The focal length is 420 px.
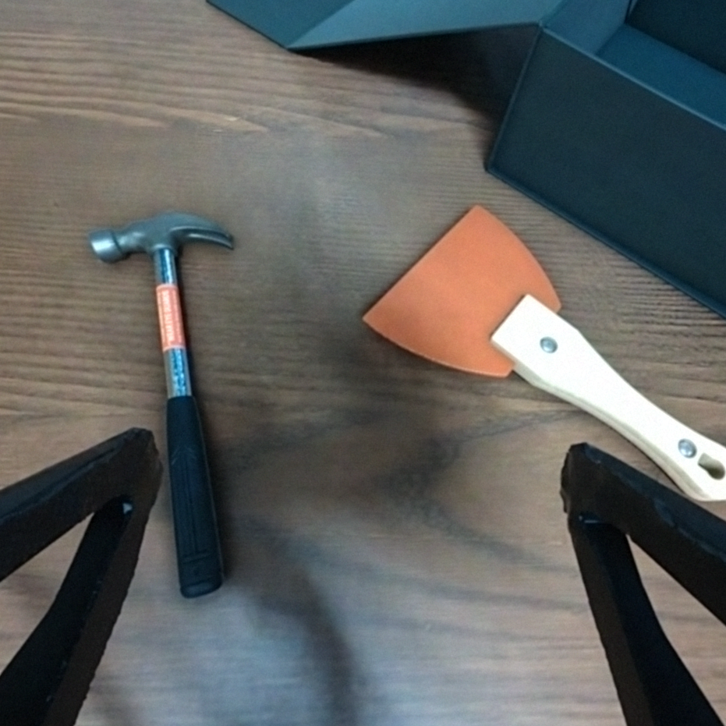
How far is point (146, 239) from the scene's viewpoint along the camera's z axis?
0.217m

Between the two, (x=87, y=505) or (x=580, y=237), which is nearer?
(x=87, y=505)

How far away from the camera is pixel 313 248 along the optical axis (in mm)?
236

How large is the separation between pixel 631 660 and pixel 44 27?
1.445ft

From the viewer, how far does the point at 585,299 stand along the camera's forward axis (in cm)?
23.1

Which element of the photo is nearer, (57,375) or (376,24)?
(57,375)

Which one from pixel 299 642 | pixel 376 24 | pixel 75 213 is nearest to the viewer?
pixel 299 642

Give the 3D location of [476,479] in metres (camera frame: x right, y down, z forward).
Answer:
(0.052, 0.053, 0.193)

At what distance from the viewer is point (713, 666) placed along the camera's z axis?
168mm

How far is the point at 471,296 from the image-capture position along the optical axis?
213 millimetres

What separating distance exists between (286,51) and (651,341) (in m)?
0.300

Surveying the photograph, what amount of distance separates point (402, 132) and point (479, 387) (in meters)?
0.176

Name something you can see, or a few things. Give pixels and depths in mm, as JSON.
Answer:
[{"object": "orange scraper", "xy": [509, 309], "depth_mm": 211}]

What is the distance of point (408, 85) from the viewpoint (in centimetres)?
28.8

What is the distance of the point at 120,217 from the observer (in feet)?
0.780

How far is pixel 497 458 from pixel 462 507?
1.11 inches

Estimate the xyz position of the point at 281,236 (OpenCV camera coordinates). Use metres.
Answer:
(-0.045, -0.070, 0.238)

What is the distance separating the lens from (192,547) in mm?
166
